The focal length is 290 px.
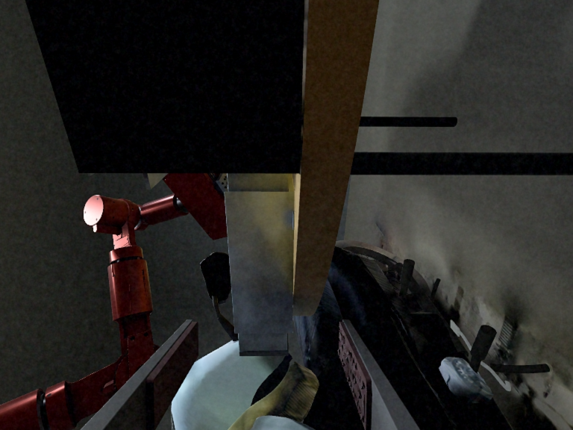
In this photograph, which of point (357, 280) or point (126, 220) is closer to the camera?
point (126, 220)

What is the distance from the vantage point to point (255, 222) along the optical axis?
199 mm

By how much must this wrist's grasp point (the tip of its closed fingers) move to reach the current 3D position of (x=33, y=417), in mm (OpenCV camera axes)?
(-280, 165, 176)

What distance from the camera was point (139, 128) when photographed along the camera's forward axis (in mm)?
116

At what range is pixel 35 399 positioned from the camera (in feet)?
1.14

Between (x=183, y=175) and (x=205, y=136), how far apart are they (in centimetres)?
36.3

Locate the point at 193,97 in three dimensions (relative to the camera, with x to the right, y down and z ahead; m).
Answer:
(-0.035, -0.045, 0.112)

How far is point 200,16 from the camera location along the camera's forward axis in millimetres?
101

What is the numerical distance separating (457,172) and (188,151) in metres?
0.51

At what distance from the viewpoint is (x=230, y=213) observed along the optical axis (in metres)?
0.20

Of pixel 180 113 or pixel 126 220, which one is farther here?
pixel 126 220

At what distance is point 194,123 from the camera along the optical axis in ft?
0.38

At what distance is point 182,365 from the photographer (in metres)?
0.14

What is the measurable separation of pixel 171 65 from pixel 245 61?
2.7 cm

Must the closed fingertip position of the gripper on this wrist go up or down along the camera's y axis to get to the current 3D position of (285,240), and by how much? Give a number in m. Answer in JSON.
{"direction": "up", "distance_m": 0.050}

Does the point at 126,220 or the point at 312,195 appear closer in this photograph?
the point at 312,195

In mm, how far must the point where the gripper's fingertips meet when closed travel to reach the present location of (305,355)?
735

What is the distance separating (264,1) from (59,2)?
0.07m

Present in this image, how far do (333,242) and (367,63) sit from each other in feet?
0.30

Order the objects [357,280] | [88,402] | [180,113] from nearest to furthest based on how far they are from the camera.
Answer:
1. [180,113]
2. [88,402]
3. [357,280]

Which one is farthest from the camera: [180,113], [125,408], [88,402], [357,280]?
[357,280]

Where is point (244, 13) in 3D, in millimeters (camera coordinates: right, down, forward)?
(-14, -69, 100)

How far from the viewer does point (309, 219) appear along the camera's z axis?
0.15 m

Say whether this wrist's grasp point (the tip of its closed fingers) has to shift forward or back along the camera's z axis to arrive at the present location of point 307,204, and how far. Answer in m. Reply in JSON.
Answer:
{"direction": "back", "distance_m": 0.018}

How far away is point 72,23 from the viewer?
10.1 centimetres

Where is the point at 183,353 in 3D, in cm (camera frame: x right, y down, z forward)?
(-4.8, 6.5, 13.8)

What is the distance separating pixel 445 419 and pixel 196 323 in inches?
28.27
